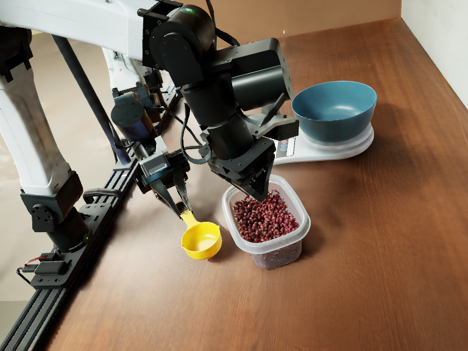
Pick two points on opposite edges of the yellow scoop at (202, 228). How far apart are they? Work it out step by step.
Real span ≈ 5.8 cm
Opposite edges: (185, 231), (219, 227)
Apparent span = sqrt((219 - 185)^2 + (231 - 227)^2) = 34 px
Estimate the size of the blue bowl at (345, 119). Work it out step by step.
Real span ≈ 16.2 cm
Opposite edges: (292, 111), (374, 111)
Apparent span = 374 - 292 = 82 px
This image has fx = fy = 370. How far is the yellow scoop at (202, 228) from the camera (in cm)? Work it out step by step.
Distance = focal length * real span / apparent span = 370 * 5.8 / 34 = 63.1 cm
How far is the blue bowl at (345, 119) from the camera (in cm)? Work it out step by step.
Distance = focal length * real span / apparent span = 370 * 16.2 / 82 = 73.1 cm
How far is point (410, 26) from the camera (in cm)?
121.1
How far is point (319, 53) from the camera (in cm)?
122.1
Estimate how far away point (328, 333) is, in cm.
47.9
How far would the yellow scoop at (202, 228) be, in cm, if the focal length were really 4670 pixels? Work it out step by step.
Distance = focal length * real span / apparent span = 4670 * 5.8 / 34 = 796.6 cm
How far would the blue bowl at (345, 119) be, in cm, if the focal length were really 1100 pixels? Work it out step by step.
Distance = focal length * real span / apparent span = 1100 * 16.2 / 82 = 217.3 cm
